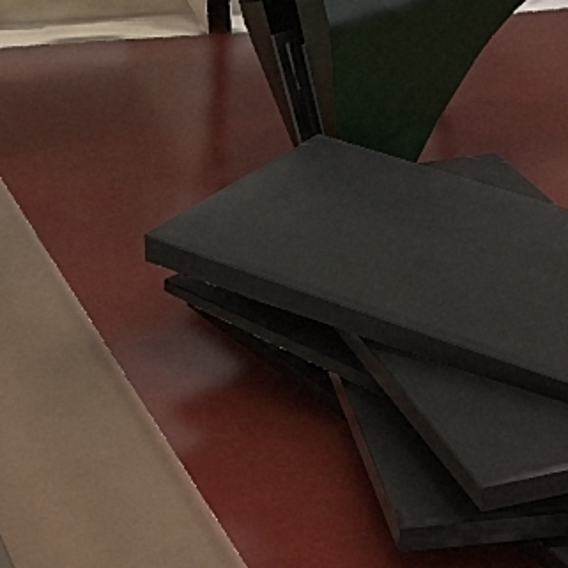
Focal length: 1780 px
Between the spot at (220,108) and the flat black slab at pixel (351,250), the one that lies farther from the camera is the spot at (220,108).
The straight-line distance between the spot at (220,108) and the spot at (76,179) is 8.6cm.
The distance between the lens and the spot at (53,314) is 54.0cm.
